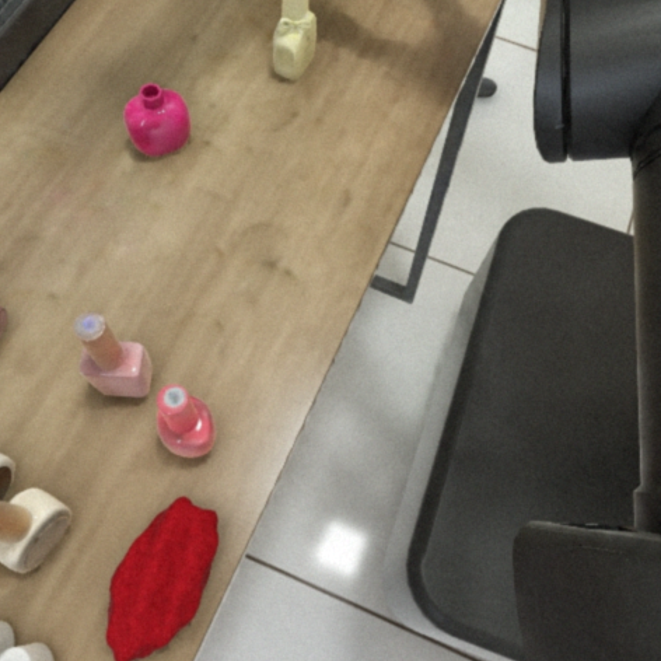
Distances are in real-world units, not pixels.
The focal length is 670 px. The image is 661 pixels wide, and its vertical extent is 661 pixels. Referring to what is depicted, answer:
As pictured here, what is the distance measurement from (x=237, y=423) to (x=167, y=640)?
0.362 feet

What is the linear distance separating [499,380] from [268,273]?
500 mm

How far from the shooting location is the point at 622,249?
0.919m

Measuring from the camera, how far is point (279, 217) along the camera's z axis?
16.80 inches

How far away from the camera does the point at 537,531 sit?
8.81 inches

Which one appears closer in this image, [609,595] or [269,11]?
[609,595]

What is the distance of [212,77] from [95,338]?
0.807 feet

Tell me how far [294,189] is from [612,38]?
23.4cm

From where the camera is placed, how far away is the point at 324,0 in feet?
1.648

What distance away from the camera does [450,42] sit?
0.494 metres

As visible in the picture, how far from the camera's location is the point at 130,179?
431mm

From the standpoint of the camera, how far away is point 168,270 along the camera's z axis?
408 millimetres

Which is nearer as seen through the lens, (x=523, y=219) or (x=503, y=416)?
(x=503, y=416)

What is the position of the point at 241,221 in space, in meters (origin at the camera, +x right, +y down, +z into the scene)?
(-0.057, -0.069, 0.424)

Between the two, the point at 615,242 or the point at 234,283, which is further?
the point at 615,242

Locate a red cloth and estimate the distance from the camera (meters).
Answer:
(153, 581), 0.321 meters

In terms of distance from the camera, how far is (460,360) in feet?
2.881

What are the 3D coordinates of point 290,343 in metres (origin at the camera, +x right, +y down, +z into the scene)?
(-0.023, 0.008, 0.395)
